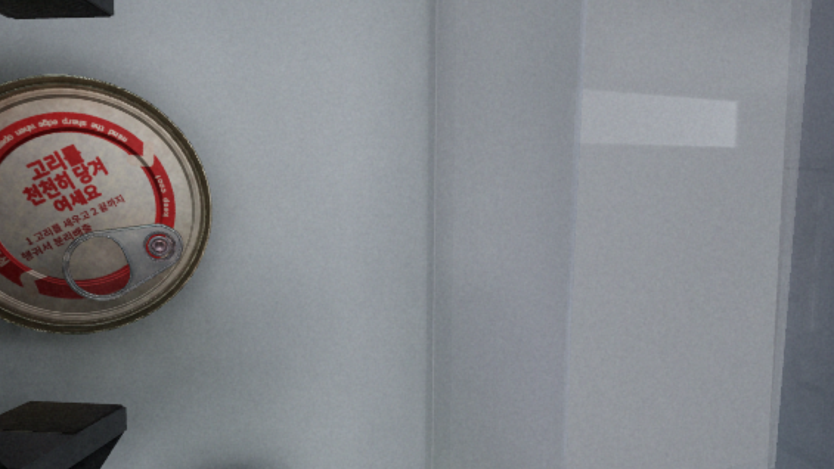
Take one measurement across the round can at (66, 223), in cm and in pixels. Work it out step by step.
Physical size ~ 7.6 cm
Edge pixels: (66, 74), (66, 334)
Size in the image = 334 - 74 = 260 px
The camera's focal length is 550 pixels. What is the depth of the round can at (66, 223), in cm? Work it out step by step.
Distance = focal length * physical size / size in the image = 550 * 7.6 / 260 = 16.1 cm
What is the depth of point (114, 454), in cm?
20.1
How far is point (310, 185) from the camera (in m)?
0.222
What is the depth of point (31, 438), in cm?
11.9
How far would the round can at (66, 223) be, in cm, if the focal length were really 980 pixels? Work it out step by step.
Distance = focal length * physical size / size in the image = 980 * 7.6 / 260 = 28.6 cm
